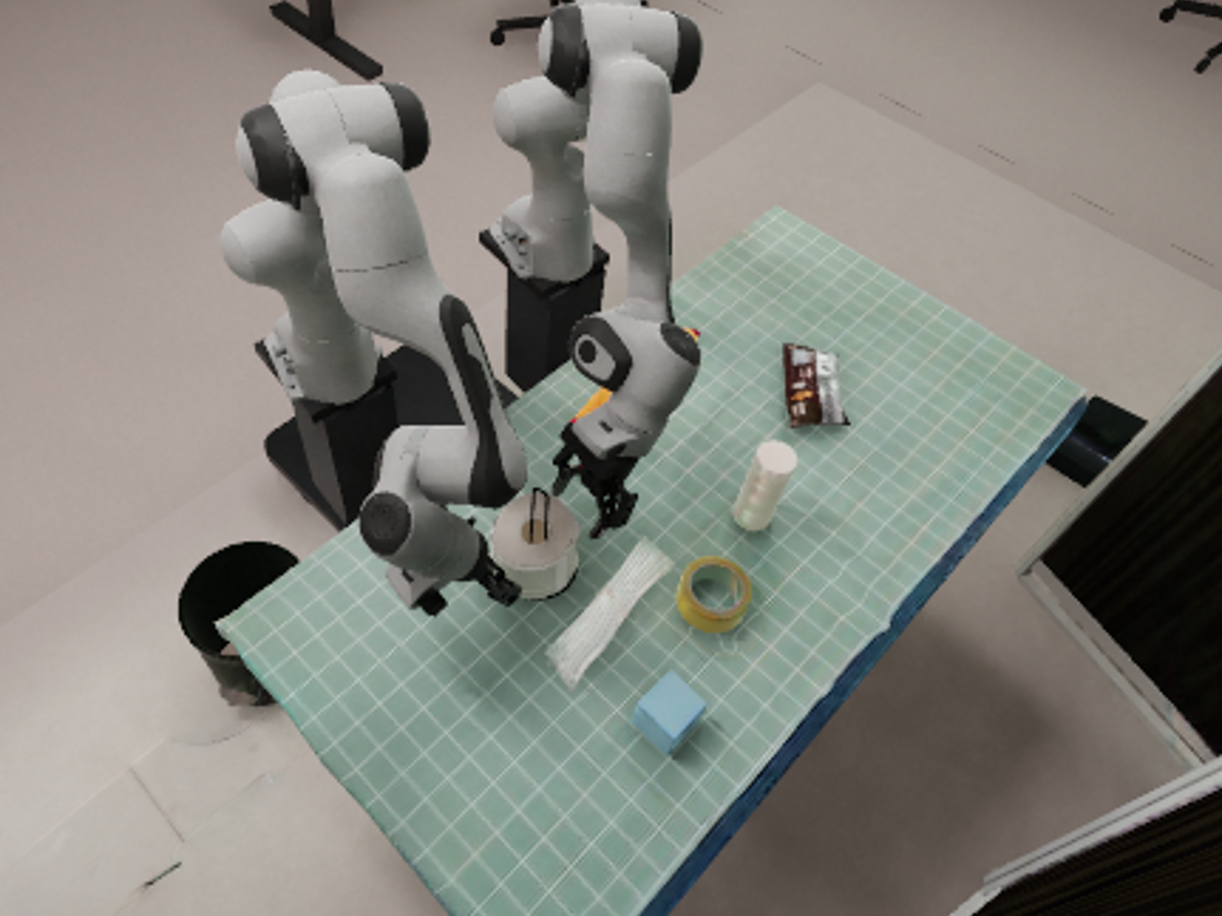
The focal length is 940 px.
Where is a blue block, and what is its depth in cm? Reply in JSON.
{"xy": [673, 696], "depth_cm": 126.2}
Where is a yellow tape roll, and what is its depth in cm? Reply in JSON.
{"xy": [730, 571], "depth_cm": 140.5}
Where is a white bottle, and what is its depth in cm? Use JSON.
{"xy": [764, 494], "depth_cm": 141.5}
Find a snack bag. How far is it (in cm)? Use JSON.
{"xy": [823, 401], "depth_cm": 161.7}
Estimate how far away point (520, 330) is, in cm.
196.8
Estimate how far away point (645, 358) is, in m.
1.231
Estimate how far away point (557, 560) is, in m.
1.333
